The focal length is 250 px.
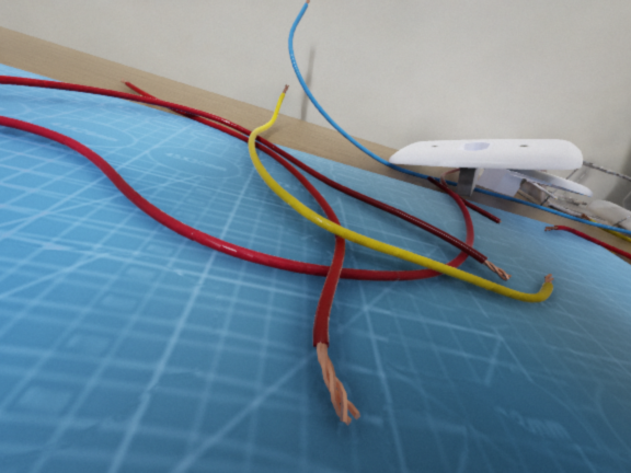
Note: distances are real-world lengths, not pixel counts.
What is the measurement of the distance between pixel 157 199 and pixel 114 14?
0.29m

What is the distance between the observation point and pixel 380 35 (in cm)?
26.1

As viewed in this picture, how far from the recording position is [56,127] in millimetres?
107

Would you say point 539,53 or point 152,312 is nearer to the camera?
point 152,312

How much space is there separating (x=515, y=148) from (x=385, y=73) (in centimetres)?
15.8

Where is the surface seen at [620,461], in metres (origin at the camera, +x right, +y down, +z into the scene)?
(0.075, 0.056, 0.068)

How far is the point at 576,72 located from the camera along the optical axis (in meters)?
0.29

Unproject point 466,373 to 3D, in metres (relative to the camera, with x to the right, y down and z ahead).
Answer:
(0.041, 0.039, 0.073)

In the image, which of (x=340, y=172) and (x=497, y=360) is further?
(x=340, y=172)

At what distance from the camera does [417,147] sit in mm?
240

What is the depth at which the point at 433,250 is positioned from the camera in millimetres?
127

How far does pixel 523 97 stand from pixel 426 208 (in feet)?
0.82

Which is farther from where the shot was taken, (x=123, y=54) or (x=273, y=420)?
(x=123, y=54)

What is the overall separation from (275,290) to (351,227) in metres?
0.06

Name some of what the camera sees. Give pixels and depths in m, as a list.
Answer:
- yellow wire [542, 296]: 0.118 m
- tilted white socket [570, 153]: 0.175 m

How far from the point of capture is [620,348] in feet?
0.36

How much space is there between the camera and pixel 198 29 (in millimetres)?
247

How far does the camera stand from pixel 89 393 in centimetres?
4.1
